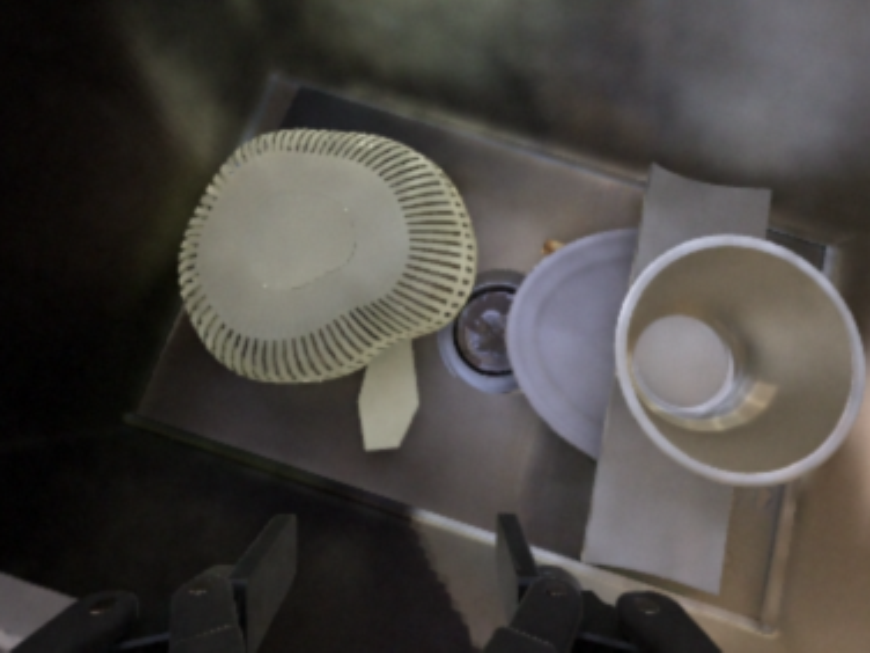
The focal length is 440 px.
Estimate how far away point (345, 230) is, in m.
0.265
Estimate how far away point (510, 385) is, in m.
0.379
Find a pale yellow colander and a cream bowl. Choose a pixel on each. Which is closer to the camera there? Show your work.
Pale yellow colander: pixel (318, 267), depth ≈ 26.2 cm
Cream bowl: pixel (757, 385), depth ≈ 31.7 cm
Depths: 26.2 < 31.7
Closer to the camera: pale yellow colander
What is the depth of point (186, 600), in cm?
9.7
